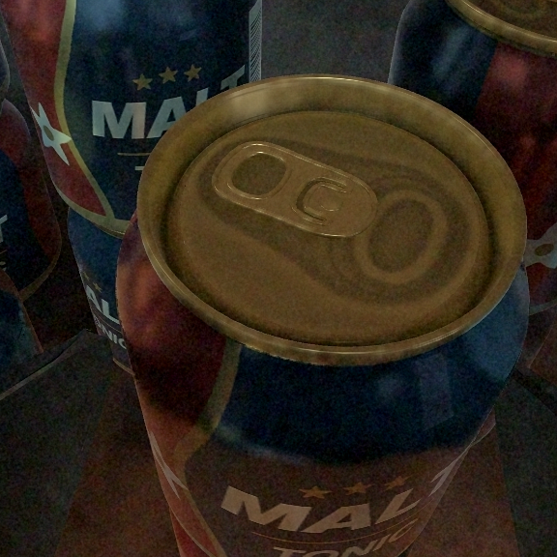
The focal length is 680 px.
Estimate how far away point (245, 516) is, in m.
0.106
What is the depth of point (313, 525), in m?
0.103
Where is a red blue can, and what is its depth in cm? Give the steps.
Location: (294, 237)
Edges: (123, 338), (527, 324)
Size in the image = sqrt((527 - 123)^2 + (338 - 324)^2) = 404 px
Real size ≈ 5.6 cm
Depth = focal length * real size / size in the image = 680 * 5.6 / 404 = 9.4 cm
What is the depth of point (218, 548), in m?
0.126
